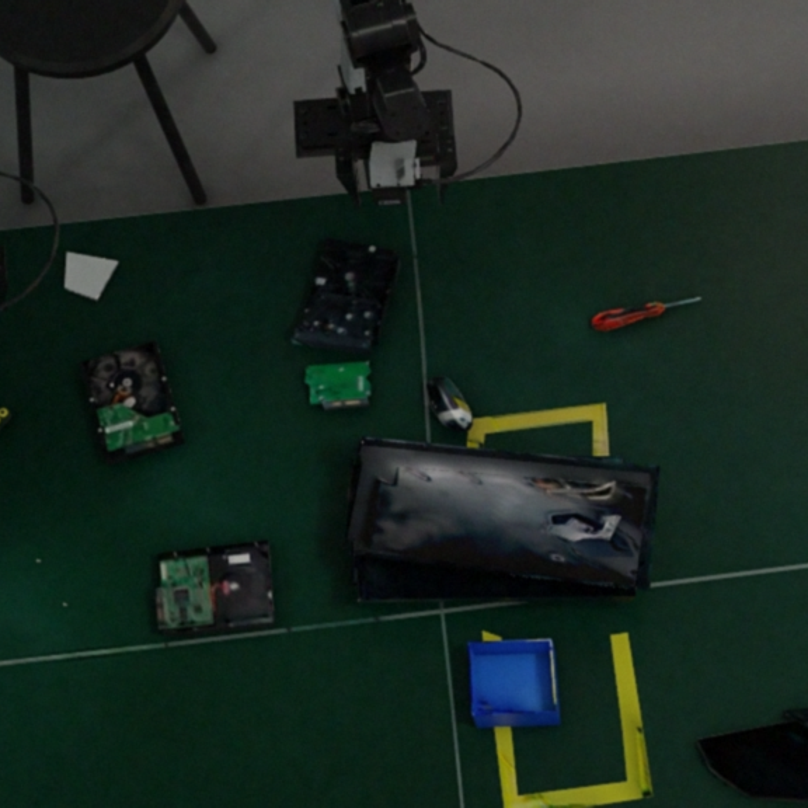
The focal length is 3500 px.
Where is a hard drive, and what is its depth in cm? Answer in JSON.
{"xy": [114, 382], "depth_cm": 447.6}
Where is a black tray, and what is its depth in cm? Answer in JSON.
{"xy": [424, 521], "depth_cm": 434.4}
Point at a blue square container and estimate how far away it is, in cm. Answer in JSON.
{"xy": [505, 669], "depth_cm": 434.3}
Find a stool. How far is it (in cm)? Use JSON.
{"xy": [65, 38], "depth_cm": 503.4}
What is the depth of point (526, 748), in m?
4.306
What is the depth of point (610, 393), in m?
4.496
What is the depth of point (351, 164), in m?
4.195
